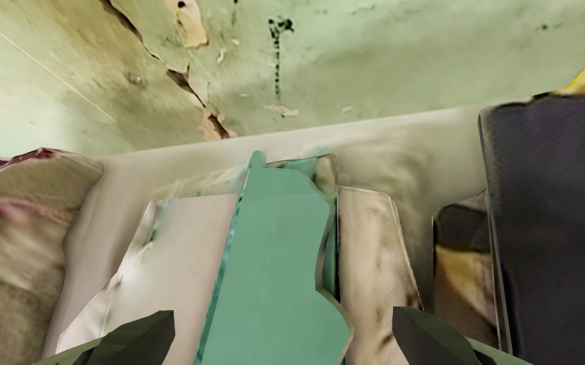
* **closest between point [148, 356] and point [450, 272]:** point [148, 356]
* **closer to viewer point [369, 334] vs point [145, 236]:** point [369, 334]
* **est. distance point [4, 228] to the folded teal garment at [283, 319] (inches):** 10.8
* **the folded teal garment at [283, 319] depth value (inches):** 5.6
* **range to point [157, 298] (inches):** 7.8
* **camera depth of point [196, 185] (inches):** 11.1
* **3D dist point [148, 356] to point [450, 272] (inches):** 5.4
